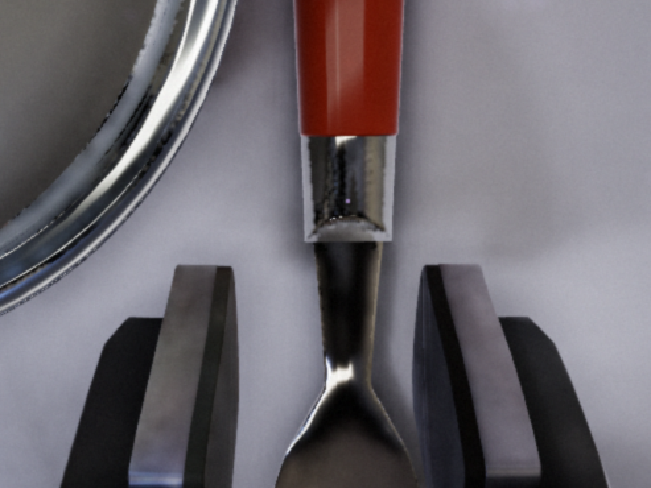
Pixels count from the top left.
<question>the depth at the small silver pot @ x=116, y=219?</question>
<answer>98 millimetres</answer>
<question>How far is the small silver pot @ x=116, y=219 from the surface at x=604, y=90?</question>
<answer>75 millimetres</answer>
<question>Say the depth of the surface at x=346, y=197.</question>
<answer>124 millimetres</answer>
<question>What depth does the camera see the surface at x=155, y=9 at?</question>
<answer>90 millimetres</answer>
